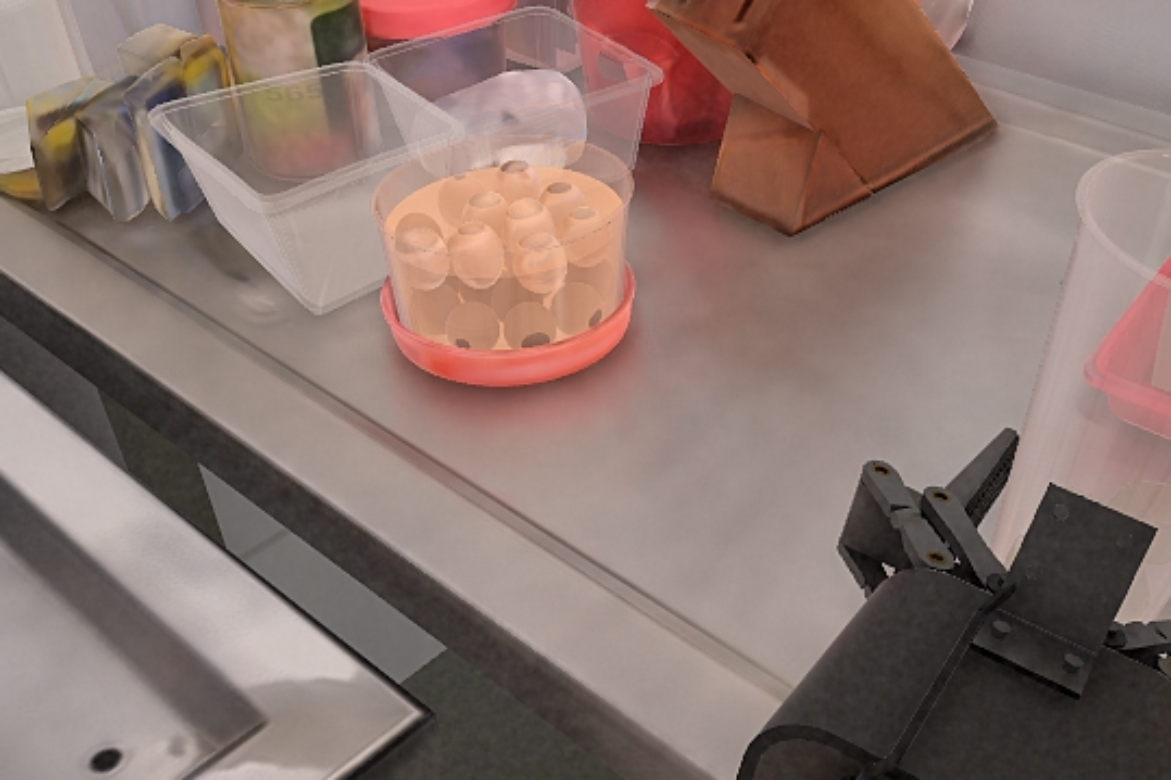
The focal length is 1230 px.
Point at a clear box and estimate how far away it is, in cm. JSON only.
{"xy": [331, 129], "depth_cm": 74.4}
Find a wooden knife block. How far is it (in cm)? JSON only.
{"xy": [870, 70], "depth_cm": 69.6}
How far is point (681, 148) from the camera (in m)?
0.81
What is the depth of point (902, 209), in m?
0.75
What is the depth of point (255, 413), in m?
0.57
